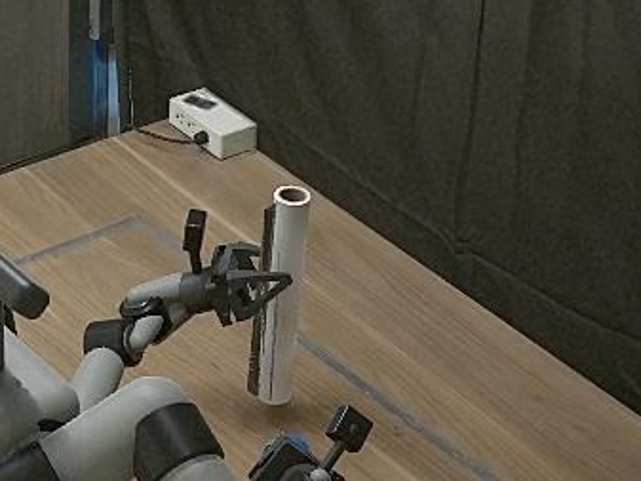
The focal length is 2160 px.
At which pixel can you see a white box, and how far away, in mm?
[223,137], 3369 mm

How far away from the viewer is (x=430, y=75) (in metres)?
3.040

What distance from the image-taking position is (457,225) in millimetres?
3085

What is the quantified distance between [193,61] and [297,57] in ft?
0.959

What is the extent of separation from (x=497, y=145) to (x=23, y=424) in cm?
103.1

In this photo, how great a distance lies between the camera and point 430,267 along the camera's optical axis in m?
3.176

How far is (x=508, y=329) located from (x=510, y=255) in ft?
0.371

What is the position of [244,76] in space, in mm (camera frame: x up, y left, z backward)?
(257, 119, -3389)

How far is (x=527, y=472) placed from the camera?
280.0cm

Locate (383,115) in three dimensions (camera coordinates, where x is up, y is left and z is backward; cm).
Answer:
(18.3, -9.1, -313.9)

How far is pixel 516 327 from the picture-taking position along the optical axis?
10.123 feet

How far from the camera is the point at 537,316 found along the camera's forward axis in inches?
119.45

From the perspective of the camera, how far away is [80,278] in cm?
310.1

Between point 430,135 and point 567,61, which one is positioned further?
point 430,135

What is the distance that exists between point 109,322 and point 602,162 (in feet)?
2.246

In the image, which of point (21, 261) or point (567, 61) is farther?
point (21, 261)

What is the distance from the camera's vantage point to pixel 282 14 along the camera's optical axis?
323.7 cm
